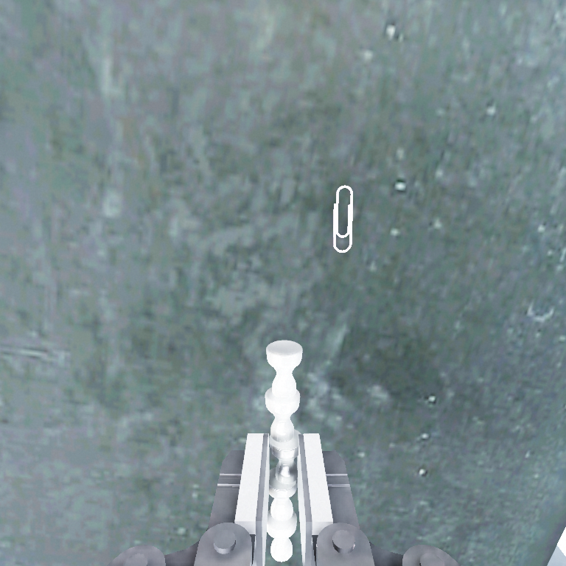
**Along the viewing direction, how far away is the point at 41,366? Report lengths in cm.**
19.1

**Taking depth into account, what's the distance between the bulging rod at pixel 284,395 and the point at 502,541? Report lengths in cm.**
18.2

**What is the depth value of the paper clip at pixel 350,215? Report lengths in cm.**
17.4

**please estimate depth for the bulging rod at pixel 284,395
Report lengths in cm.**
13.1

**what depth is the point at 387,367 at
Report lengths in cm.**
19.5

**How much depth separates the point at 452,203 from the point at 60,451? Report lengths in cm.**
2.9

